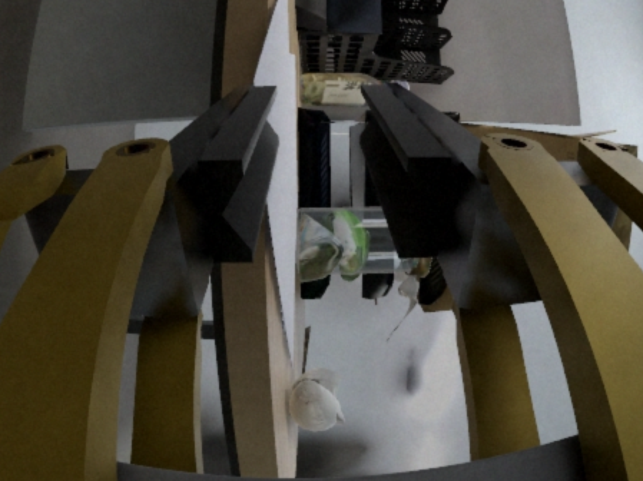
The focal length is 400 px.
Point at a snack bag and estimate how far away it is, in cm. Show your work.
Pixel: (330, 255)
Opposite edges: (299, 270), (342, 256)
Apparent size = √((342 − 299)² + (270 − 256)²) = 45 px
True size ≈ 6.3 cm
Distance from the camera = focal length × true size ÷ apparent size = 400 × 6.3 ÷ 45 = 56.0 cm
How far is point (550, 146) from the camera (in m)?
0.677
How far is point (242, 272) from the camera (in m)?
0.215
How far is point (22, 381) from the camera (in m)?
0.016
